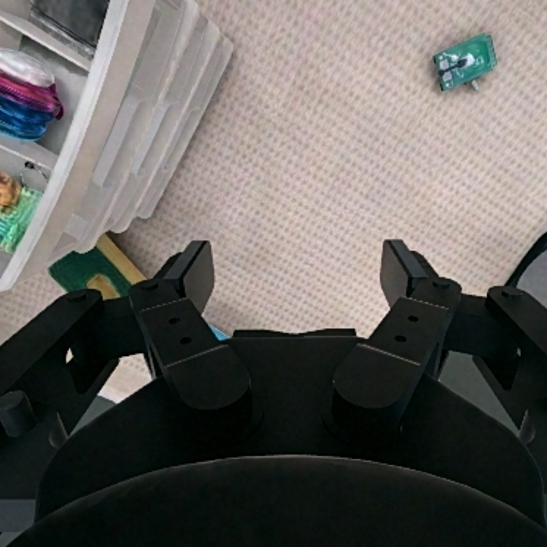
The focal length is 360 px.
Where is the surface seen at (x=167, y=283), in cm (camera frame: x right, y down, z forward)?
(-3.2, 0.3, 11.5)

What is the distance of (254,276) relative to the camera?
1.499 feet

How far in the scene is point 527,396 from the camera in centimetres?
8.3

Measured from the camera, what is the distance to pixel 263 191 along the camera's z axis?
416mm

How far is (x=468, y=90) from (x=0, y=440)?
0.437m

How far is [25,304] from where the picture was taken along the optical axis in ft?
1.649

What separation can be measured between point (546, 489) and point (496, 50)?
421mm

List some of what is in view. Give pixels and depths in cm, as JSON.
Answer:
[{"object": "small green toy", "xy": [475, 53], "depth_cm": 31.7}]

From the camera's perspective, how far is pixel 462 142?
14.72 inches

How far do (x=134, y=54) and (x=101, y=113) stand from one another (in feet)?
0.122

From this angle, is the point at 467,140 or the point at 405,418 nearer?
the point at 405,418

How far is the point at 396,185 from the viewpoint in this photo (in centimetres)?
39.9

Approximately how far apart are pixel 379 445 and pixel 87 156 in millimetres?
225

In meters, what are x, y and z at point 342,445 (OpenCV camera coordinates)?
(0.012, 0.029, 0.061)

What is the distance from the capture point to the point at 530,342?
8.2 cm

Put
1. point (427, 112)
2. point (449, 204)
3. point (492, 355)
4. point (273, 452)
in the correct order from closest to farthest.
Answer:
point (273, 452) → point (492, 355) → point (427, 112) → point (449, 204)

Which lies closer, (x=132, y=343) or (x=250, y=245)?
(x=132, y=343)

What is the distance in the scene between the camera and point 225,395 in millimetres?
62
